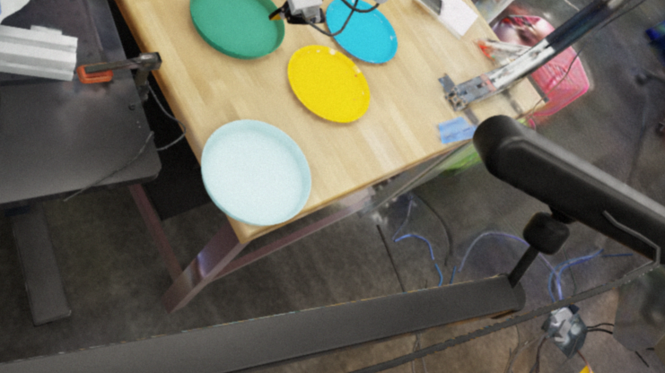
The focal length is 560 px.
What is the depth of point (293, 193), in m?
0.92
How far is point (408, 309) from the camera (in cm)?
34.2
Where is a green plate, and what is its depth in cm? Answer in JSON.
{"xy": [222, 21], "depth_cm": 103.4}
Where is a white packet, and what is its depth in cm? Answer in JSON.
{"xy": [455, 13], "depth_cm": 138.8}
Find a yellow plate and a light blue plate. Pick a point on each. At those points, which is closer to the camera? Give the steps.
Yellow plate: pixel (339, 82), depth ≈ 109.5 cm
Light blue plate: pixel (271, 192), depth ≈ 89.8 cm
Depths: 89.8 < 109.5
Closer to the camera: light blue plate
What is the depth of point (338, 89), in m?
1.08
